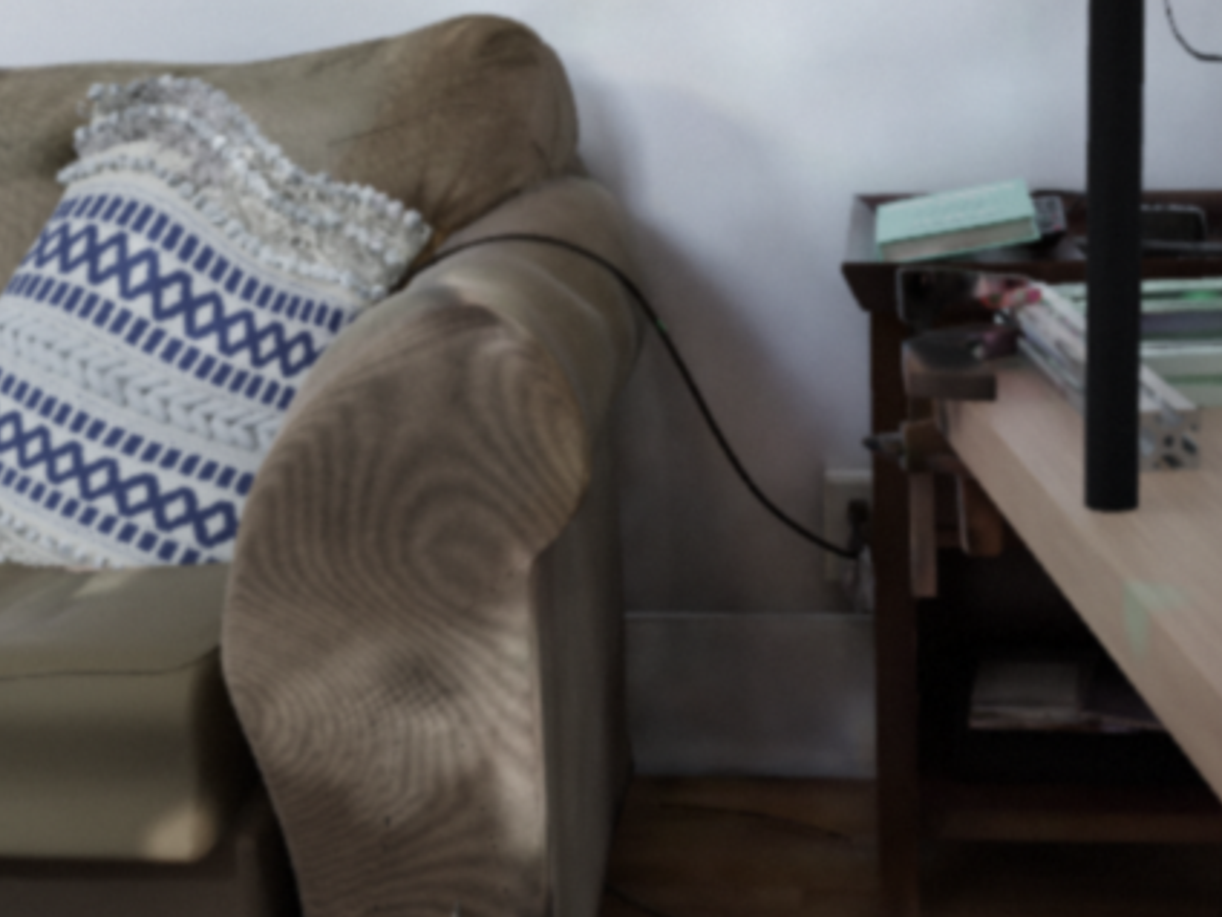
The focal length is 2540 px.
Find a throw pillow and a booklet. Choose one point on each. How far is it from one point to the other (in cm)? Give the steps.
Throw pillow: at (183, 312), depth ≈ 239.4 cm
Booklet: at (1044, 693), depth ≈ 261.5 cm
Offset in the image plane ≈ 93.3 cm
Depth offset = 261.5 − 239.4 = 22.1 cm
Distance = √(offset in the image plane² + depth offset²) = √(93.3² + 22.1²) = 95.9 cm
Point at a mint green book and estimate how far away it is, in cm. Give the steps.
Position in the image: (903, 235)
Edge pixels: (876, 236), (1034, 207)
Span in pixels = √((1034 − 876)² + (236 − 207)²) = 161 px
True span ≈ 15.9 cm
Depth = focal length × true span / span in pixels = 2540 × 15.9 / 161 = 250.8 cm
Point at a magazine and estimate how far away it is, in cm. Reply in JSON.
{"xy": [1050, 656], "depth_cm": 274.9}
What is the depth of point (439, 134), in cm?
254.6
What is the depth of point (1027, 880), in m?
2.670
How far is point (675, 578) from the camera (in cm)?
296.1
